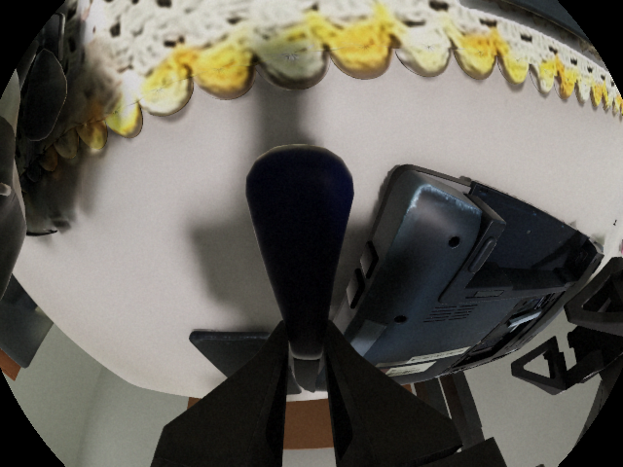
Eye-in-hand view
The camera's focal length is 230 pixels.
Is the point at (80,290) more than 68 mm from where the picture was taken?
yes

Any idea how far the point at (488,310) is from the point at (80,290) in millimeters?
The point at (488,310) and the point at (80,290) are 340 mm apart.

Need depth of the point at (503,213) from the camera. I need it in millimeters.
The range from the camera to the point at (503,213) is 97 mm.

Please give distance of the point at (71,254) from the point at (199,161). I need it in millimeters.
The straight-line distance between the point at (71,254) and the point at (199,161) is 154 mm.

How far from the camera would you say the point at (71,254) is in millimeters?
The camera is separated from the point at (71,254) by 116 mm.

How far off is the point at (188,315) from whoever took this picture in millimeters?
Seen from the camera, the point at (188,315) lies at a depth of 155 mm.

